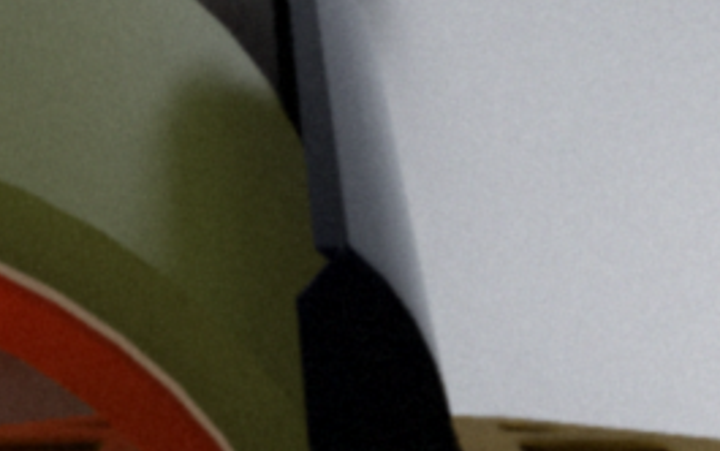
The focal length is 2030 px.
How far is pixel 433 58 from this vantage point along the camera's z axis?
0.648 ft

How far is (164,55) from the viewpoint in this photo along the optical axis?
0.536 feet

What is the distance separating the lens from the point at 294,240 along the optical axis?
163 mm

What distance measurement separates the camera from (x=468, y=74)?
0.20m

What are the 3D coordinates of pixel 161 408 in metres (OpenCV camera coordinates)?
(-0.013, 0.012, 0.132)

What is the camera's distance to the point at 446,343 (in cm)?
21.1

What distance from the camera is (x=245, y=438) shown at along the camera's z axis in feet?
0.45

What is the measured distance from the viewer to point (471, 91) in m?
0.20

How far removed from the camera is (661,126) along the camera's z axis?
0.662 feet

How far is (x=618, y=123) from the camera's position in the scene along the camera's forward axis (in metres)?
0.20
